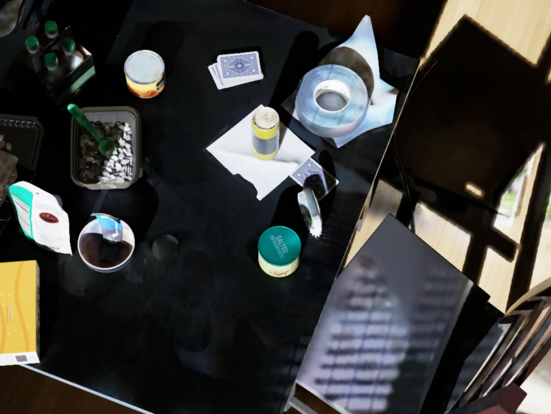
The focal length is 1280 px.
The tall drink can seen at x=263, y=120 sits 2.59 metres from the camera.
The camera depth at the surface at x=195, y=137 is 2.74 metres.
From the look of it, the paper napkin seen at x=234, y=152 is 2.72 metres from the camera.
The camera depth at the surface at x=522, y=315 is 2.75 metres.
Measured from the camera, the surface at x=275, y=255 is 2.56 metres away.
The distance from the surface at x=275, y=255 to the tall drink can seen at x=263, y=120 is 0.27 metres.
